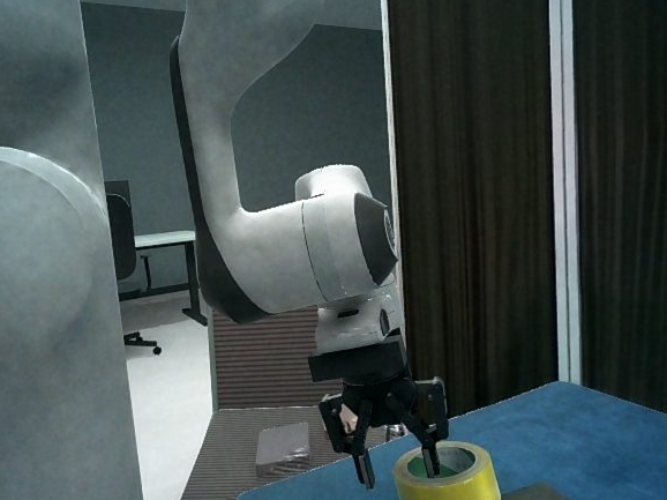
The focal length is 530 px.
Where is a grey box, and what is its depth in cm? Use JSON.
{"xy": [293, 453], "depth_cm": 118.6}
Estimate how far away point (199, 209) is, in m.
0.457
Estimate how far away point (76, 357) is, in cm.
27.3
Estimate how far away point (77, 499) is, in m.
0.306
